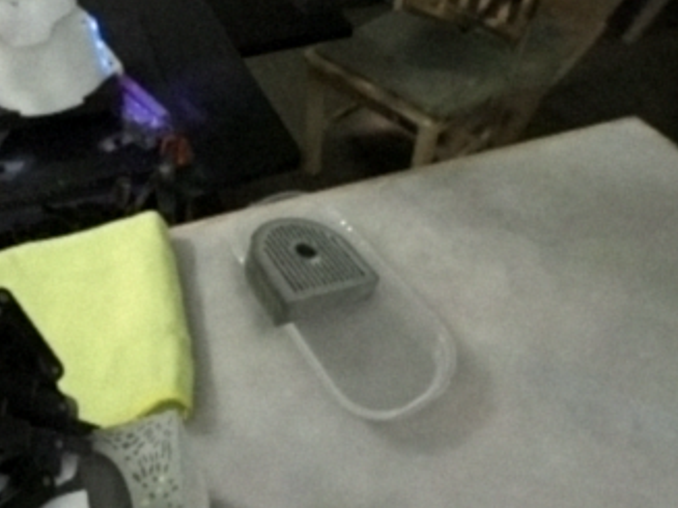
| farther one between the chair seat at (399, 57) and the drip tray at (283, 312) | The chair seat. |
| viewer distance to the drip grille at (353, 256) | 20.4 inches. |
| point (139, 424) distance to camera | 11.9 inches. |
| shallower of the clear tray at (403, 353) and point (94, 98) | The clear tray at (403, 353). |
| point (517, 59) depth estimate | 56.1 inches. |
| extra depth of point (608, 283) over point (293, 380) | 3.5 inches. |
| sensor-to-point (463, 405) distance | 18.6 inches. |
